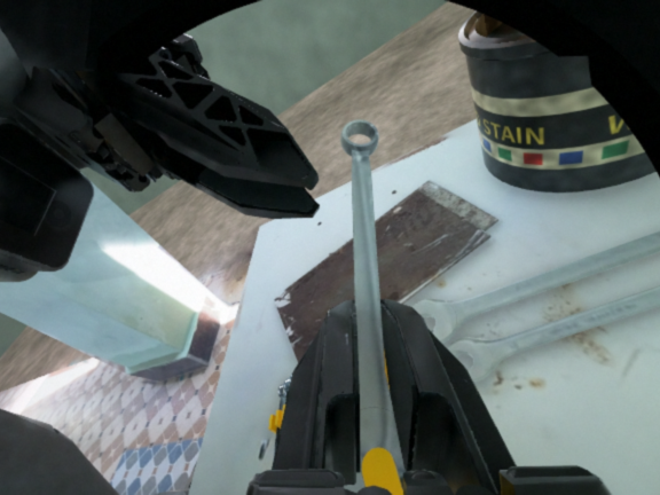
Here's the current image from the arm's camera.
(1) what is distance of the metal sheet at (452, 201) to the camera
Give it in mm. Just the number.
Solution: 272
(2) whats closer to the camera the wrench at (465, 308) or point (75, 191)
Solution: point (75, 191)
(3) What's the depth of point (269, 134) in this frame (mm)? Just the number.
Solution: 100
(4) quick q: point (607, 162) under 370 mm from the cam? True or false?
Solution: True.
